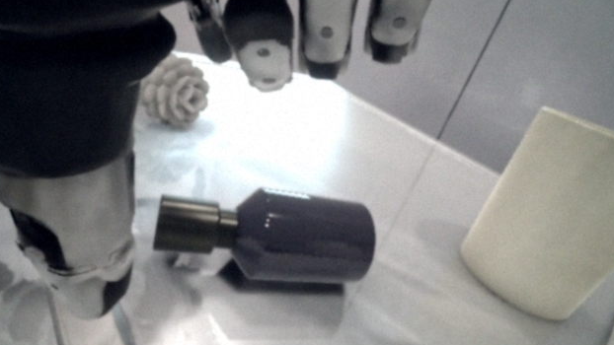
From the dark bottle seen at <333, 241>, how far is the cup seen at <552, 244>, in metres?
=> 0.135 m.
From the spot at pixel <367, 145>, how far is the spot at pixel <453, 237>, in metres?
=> 0.173 m.
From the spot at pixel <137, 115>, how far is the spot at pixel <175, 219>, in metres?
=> 0.180 m.
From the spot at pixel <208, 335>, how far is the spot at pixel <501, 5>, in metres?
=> 0.874 m.
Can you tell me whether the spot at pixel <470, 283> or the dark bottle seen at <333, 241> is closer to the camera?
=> The dark bottle seen at <333, 241>.
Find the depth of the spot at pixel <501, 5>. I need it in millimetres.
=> 753 mm.
